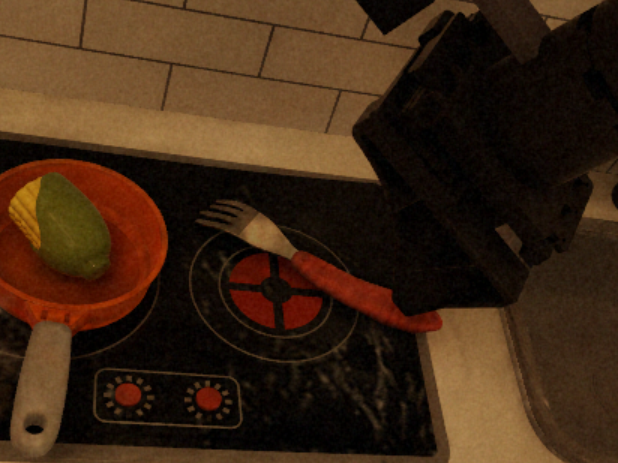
[request] the depth at the fork seen at <267, 241> (cm)? Round it. Reply in plain English.
[reply] Its depth is about 54 centimetres.
[request] Camera distance of the point at <137, 29> (cm)? Round it. Reply in plain English.
[reply] The depth is 55 centimetres.
[request] What is the depth value of the point at <12, 195> (cm)? Round it. Reply in plain English.
[reply] Estimated at 51 centimetres.
[request] Could you figure out which of the point at <326, 141> and the point at <350, 366> is farther away? Reply in plain English.
[reply] Looks like the point at <326, 141>.
[request] Depth reading at the point at <240, 259> (cm)? Round it. Reply in plain English.
[reply] It's roughly 53 centimetres from the lens.
[request] Let me know the depth of the point at <371, 376>. Measure in cm. Round it. Reply in plain English.
[reply] It's about 51 centimetres away.
[request] What's the depth to the point at <146, 72> (cm)? Round it. Reply in plain English.
[reply] It's roughly 58 centimetres from the lens.
